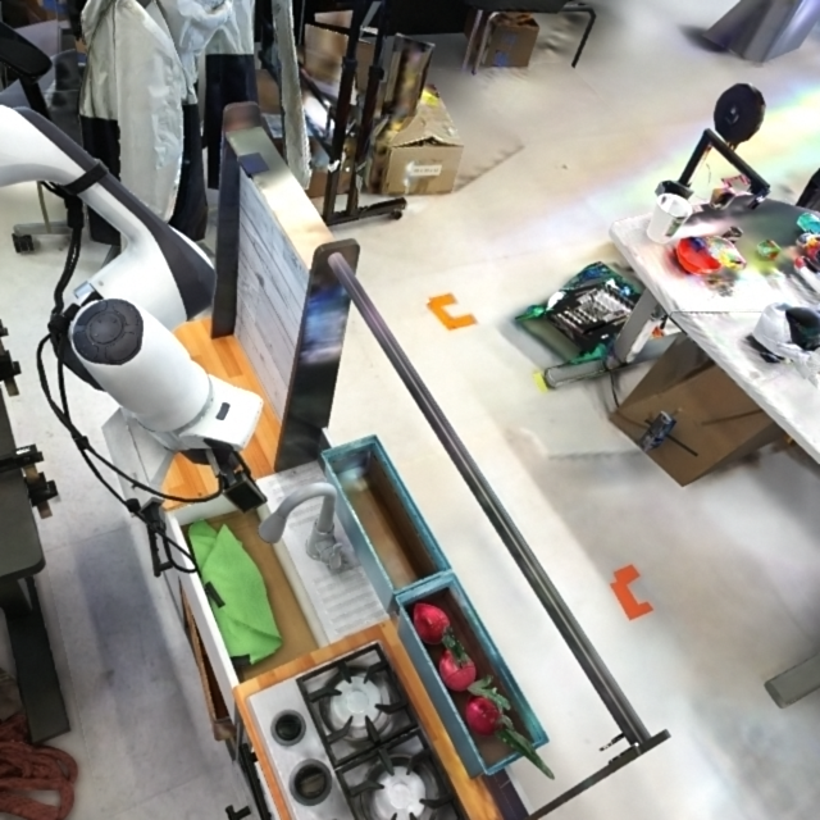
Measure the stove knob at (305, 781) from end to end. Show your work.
Actual size ≈ 4.4 cm
Endpoints: (294, 781), (326, 781)
Size in pixels = 326 - 294 = 32 px
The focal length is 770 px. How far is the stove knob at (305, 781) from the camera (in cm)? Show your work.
Distance from the camera = focal length × actual size / size in pixels = 770 × 4.4 / 32 = 105.9 cm
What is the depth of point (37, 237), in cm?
240.6
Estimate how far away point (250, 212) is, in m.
1.274
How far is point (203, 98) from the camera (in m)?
2.121
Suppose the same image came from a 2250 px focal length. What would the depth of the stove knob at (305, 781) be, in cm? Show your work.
Distance from the camera = focal length × actual size / size in pixels = 2250 × 4.4 / 32 = 309.4 cm
